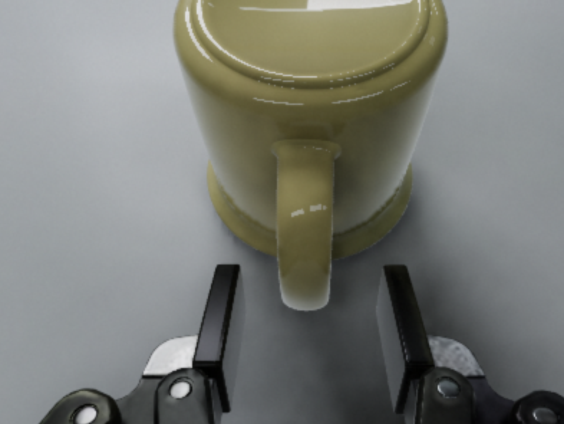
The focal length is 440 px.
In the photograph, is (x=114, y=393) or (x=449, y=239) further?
(x=449, y=239)

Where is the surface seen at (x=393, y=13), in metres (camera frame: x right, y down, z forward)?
(0.034, -0.059, 0.132)

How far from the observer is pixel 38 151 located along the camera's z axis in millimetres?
224

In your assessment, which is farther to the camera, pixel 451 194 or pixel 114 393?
pixel 451 194

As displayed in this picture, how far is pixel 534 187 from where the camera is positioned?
19.9 centimetres

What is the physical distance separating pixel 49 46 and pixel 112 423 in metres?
0.242

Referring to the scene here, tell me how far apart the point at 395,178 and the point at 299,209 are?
0.058m

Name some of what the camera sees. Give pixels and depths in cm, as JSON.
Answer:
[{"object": "yellow cup", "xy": [332, 86], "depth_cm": 11.7}]

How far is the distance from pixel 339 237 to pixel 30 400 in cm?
13.1

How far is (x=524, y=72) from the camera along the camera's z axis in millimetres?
236

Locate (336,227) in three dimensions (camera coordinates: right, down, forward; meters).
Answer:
(0.022, 0.006, 0.170)

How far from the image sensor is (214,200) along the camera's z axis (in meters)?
0.199

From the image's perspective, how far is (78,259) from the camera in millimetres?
193

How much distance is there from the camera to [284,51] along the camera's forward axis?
4.97 inches

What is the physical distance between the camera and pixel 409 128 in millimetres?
137

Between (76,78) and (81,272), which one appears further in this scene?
(76,78)

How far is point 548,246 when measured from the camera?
0.601 ft

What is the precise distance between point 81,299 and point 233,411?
0.257 ft
